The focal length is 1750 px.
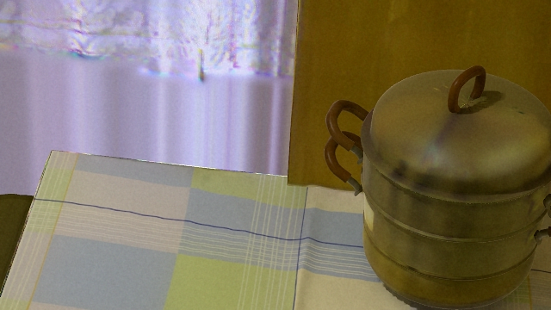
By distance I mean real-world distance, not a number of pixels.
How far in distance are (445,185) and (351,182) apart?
198mm

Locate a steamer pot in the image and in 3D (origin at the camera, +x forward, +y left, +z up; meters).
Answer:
(441, 269), at (2.394, -0.226, -0.156)

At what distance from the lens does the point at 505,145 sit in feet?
7.625

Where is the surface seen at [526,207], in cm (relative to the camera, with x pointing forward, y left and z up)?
(235.3, -33.7, -7.1)

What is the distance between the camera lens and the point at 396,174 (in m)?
2.345

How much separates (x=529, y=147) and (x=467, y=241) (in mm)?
150

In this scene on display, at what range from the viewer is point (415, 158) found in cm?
231.8

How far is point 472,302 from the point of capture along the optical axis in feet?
7.981

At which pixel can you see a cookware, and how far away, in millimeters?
(411, 136), 2336 millimeters

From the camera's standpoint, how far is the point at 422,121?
2352mm

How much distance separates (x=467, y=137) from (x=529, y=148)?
0.278 ft

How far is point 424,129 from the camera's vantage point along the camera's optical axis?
234.0 cm

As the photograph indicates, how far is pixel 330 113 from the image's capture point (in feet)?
8.030

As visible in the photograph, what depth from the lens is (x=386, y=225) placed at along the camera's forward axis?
7.889 feet

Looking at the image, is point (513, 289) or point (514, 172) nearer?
point (514, 172)

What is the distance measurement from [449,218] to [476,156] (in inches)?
3.62

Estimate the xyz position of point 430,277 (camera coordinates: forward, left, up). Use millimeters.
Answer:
(2410, -214, -169)
